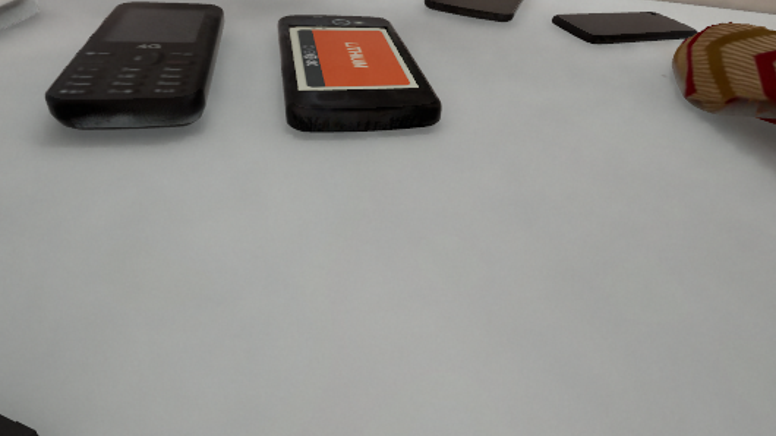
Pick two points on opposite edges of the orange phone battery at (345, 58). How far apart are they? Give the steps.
Real span ≈ 5.4 cm
Opposite edges: (294, 58), (402, 58)
Span in the image = 402 − 294 = 108 px
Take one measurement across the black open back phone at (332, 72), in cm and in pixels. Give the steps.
Real span ≈ 6.7 cm
Opposite edges: (281, 74), (421, 70)
Span in the image = √((421 − 281)² + (74 − 70)²) = 140 px
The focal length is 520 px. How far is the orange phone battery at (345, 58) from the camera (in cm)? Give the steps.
Distance from the camera = focal length × real span ÷ span in the image = 520 × 5.4 ÷ 108 = 26.0 cm
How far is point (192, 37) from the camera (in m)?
0.254
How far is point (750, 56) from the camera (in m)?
0.260
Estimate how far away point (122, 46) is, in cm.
23.6
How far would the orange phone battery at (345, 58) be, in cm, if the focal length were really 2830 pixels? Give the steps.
Distance from the camera = focal length × real span ÷ span in the image = 2830 × 5.4 ÷ 108 = 141.5 cm
